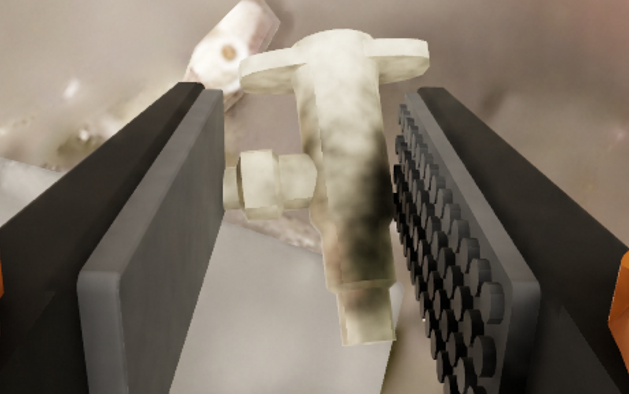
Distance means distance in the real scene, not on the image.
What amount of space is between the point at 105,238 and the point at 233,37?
145 mm

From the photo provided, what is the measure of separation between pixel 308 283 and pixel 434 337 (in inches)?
3.39

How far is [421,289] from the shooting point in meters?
0.082

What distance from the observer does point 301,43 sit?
113mm

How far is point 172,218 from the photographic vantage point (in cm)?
6.8

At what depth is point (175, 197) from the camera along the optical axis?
6.9cm

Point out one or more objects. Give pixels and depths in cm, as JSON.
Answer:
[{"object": "valve fitting", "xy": [353, 203], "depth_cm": 10.4}]

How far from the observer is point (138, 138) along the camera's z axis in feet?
0.252

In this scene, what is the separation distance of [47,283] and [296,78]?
0.245 feet

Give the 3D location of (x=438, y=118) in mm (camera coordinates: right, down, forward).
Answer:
(16, -10, 91)

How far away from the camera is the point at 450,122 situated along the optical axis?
8.7 cm

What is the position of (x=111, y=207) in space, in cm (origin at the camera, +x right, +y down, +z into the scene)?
(-1.8, 0.1, 5.9)

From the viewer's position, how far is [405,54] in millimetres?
113

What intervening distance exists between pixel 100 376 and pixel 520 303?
0.031 metres

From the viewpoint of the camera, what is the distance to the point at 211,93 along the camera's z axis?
0.103m

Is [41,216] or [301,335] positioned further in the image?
[301,335]

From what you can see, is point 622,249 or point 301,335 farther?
point 301,335
